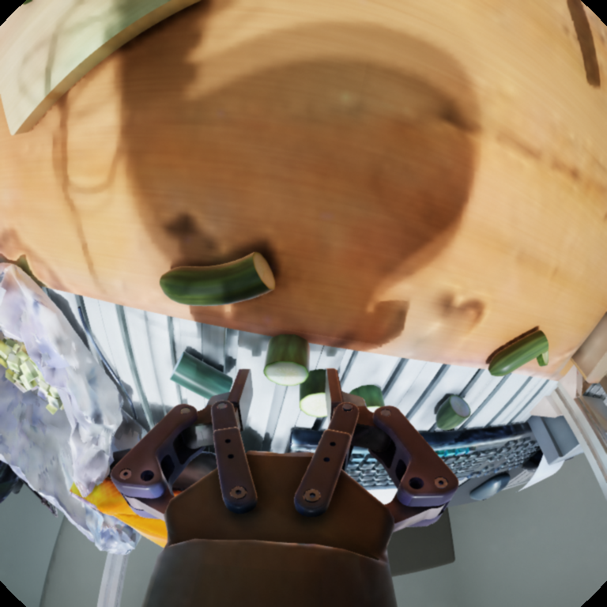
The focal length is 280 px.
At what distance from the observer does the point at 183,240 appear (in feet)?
0.508

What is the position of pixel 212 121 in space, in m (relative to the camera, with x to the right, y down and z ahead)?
(-0.046, -0.093, 0.119)

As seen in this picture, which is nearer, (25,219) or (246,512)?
(246,512)

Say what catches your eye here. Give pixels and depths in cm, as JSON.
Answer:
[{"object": "green cucumber", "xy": [250, 282], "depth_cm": 14.4}, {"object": "computer mouse", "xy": [490, 488], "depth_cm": 39.8}]

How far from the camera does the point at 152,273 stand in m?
0.166

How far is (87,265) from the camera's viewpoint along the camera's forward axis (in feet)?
0.528

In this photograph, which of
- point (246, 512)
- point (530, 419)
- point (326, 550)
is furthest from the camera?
point (530, 419)

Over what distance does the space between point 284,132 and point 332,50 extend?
0.166ft

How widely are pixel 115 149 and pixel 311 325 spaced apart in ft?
0.549

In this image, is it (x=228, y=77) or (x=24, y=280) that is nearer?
(x=228, y=77)

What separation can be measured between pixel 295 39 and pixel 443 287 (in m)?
0.171

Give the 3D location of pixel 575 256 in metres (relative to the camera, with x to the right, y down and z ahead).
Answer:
(0.224, -0.039, 0.154)

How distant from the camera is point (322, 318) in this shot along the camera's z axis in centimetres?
18.5

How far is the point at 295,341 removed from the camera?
187 mm

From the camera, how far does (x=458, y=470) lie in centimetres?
31.1

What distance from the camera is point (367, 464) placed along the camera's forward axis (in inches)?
10.53

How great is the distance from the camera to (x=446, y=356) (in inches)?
8.18
